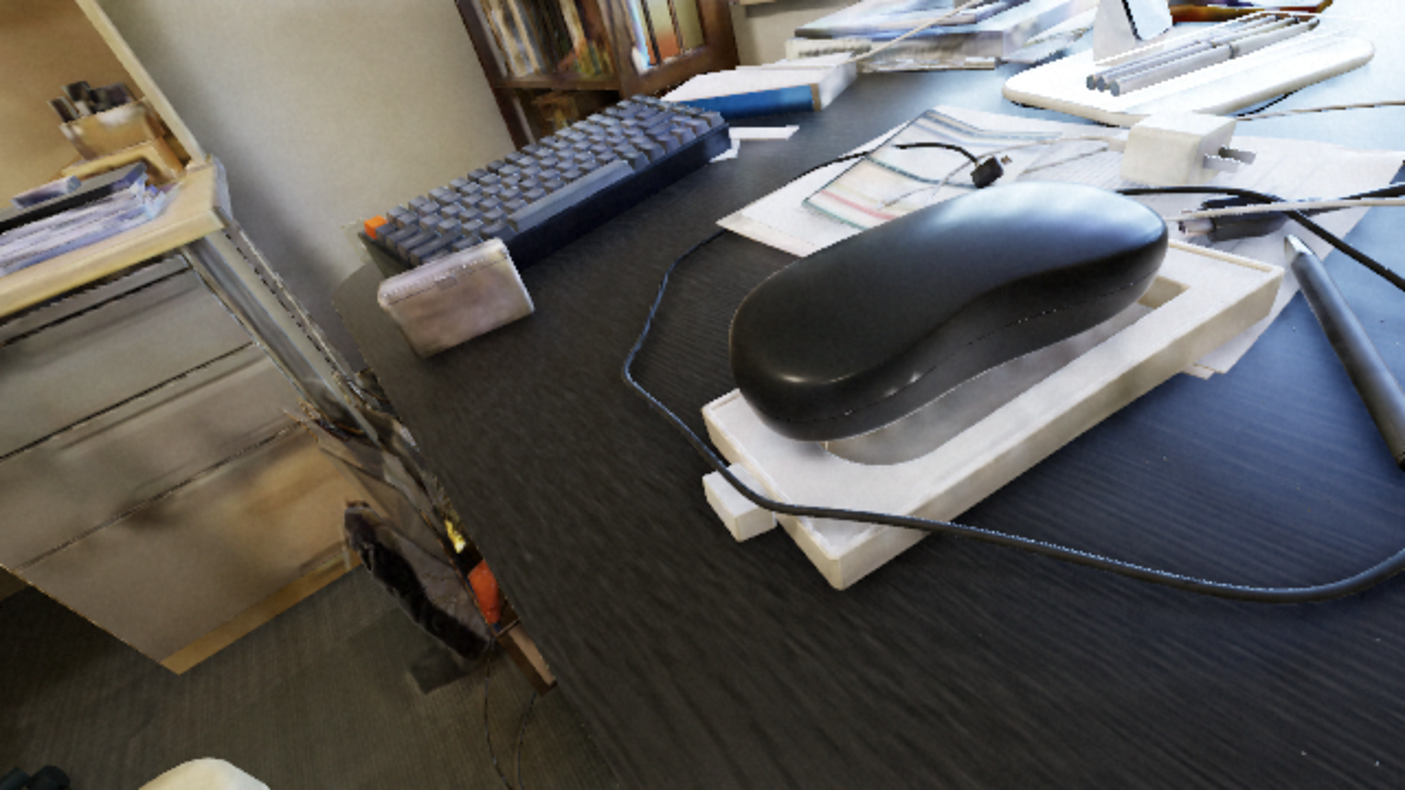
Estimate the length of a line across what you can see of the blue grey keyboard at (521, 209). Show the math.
True size ≈ 31.7 cm
Edges: (384, 274), (721, 116)
Apparent size = sqrt((721 - 384)^2 + (274 - 116)^2) = 372 px
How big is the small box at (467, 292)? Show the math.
True size ≈ 8.0 cm
Edges: (393, 324), (517, 271)
Apparent size = sqrt((517 - 393)^2 + (324 - 271)^2) = 135 px
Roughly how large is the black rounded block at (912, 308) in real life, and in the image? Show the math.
True size ≈ 16.4 cm
Edges: (739, 391), (1138, 201)
Apparent size = sqrt((1138 - 739)^2 + (391 - 201)^2) = 442 px
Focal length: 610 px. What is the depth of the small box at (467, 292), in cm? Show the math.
Distance from the camera = focal length * true size / apparent size = 610 * 8.0 / 135 = 36.1 cm
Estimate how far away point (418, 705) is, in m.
1.021
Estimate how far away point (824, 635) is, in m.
0.180
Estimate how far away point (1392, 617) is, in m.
0.148
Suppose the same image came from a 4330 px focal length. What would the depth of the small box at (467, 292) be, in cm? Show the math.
Distance from the camera = focal length * true size / apparent size = 4330 * 8.0 / 135 = 256.6 cm
